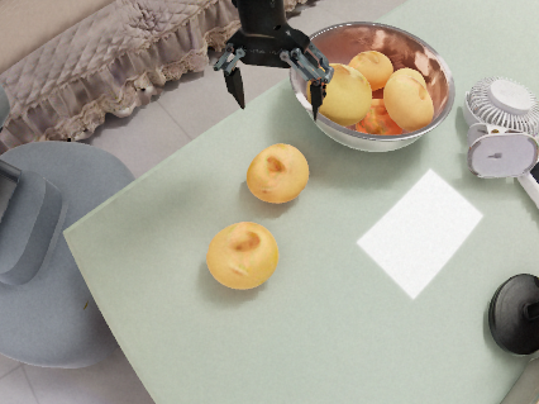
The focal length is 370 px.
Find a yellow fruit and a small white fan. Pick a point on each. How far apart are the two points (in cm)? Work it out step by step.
Yellow fruit: at (278, 177), depth ≈ 49.0 cm
Small white fan: at (504, 117), depth ≈ 46.7 cm
Offset across the image ≈ 37.8 cm
Depth offset = 49.0 − 46.7 = 2.3 cm
Distance = √(offset across the image² + depth offset²) = √(37.8² + 2.3²) = 37.9 cm
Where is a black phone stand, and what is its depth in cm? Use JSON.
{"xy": [523, 334], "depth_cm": 32.5}
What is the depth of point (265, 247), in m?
0.43
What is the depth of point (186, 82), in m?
1.28
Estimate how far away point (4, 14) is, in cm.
95.5
